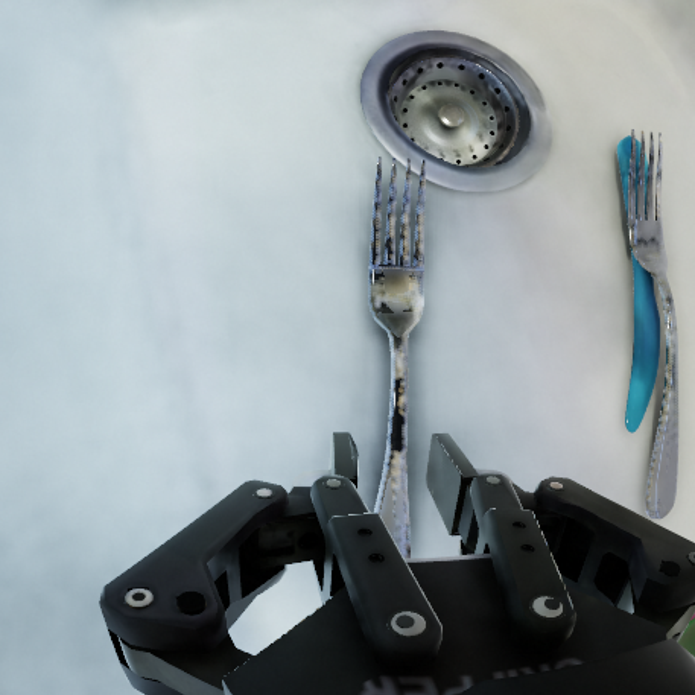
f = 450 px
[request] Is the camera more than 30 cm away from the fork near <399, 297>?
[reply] No
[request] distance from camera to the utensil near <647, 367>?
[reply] About 21 cm
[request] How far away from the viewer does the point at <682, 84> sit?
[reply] About 22 cm
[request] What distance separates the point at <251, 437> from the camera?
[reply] About 20 cm
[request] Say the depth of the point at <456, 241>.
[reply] About 21 cm
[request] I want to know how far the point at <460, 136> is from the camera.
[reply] About 25 cm
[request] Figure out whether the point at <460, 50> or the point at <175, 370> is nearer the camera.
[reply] The point at <175, 370>
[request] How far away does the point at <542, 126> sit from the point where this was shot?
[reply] About 22 cm
